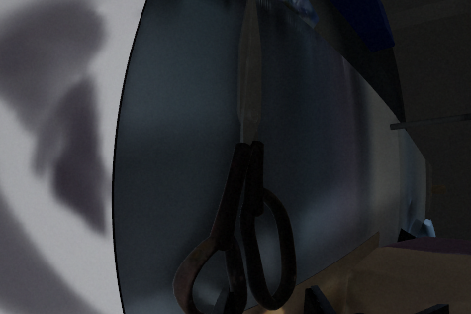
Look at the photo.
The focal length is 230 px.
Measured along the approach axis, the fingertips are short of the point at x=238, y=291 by 1.4 cm.
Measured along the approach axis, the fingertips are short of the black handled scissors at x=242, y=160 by 1.6 cm.
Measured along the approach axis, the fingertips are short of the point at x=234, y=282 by 1.4 cm.
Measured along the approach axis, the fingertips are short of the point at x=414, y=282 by 9.2 cm.
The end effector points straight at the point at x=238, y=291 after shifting 1.7 cm to the left and 0.1 cm up.
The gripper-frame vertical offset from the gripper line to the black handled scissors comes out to 7.8 cm up.
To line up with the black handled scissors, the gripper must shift left.
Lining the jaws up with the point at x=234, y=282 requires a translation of 2.0 cm to the left and 0.7 cm up.
